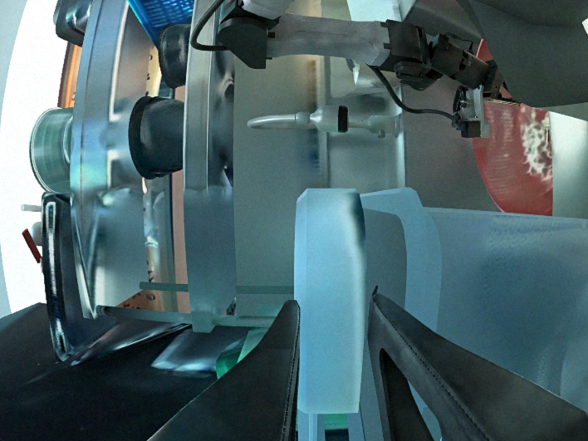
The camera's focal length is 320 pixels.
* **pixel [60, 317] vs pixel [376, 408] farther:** pixel [60, 317]
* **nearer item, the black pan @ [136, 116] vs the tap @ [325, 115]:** the tap
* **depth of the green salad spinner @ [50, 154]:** 56 cm
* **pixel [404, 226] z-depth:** 12 cm
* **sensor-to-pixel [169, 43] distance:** 56 cm
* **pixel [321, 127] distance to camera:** 46 cm
